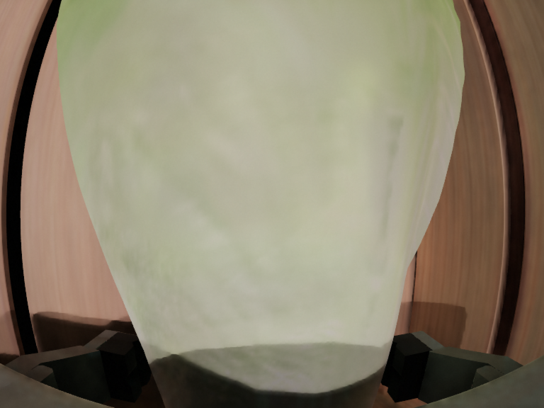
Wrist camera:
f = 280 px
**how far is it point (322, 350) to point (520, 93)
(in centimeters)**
Close to 13.8 cm.

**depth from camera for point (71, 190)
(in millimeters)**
That's 90 mm.

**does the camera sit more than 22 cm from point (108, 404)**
No.

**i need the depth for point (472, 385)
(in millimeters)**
About 46 mm from the camera.

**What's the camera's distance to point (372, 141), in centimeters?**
Maybe 4.1 cm.

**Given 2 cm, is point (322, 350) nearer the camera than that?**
No.

